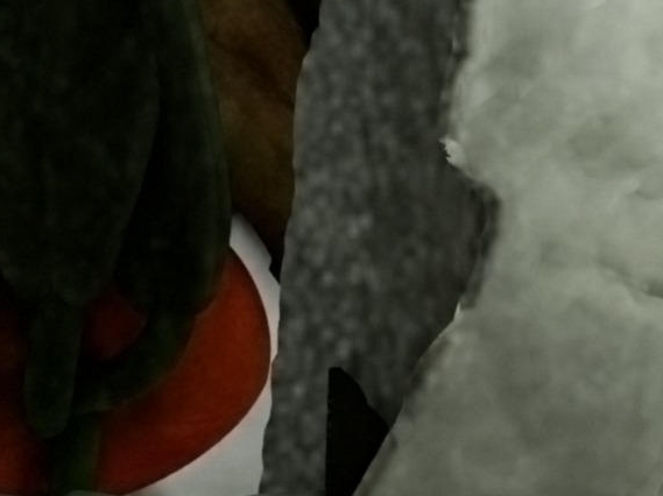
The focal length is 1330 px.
(1) Work out how the tool tip must move in its own frame to touch the red plush toy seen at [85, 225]. Reply in plain English.
Solution: You'd move 0.072 m to the left, 0.008 m up and 0.058 m forward.
